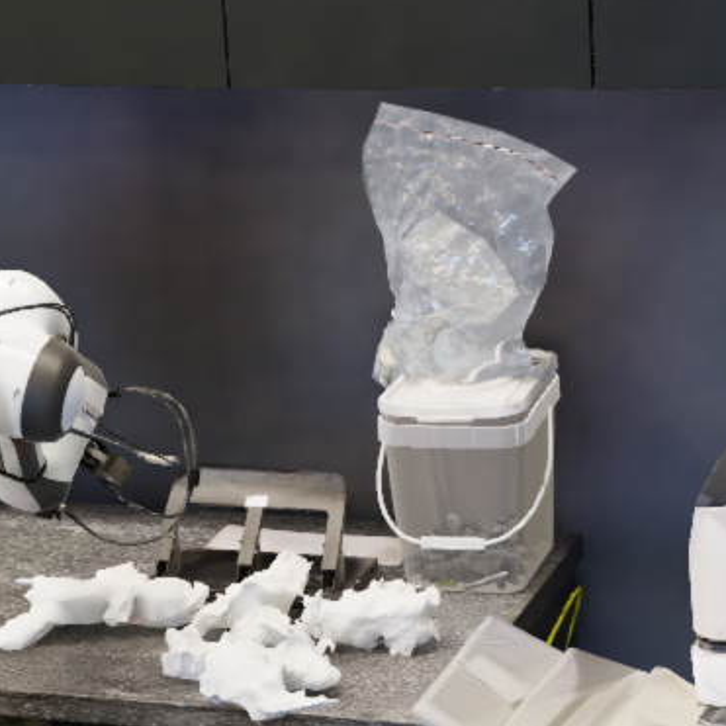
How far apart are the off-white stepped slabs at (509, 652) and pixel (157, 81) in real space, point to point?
0.80 metres
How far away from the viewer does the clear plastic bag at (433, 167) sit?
4.52 metres
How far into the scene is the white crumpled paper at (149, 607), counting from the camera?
4.46 metres
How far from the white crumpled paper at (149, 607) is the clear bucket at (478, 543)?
0.41 metres
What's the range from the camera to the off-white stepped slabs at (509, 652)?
4.22 metres
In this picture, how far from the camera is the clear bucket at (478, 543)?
4.50 metres
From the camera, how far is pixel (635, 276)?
4.60 metres
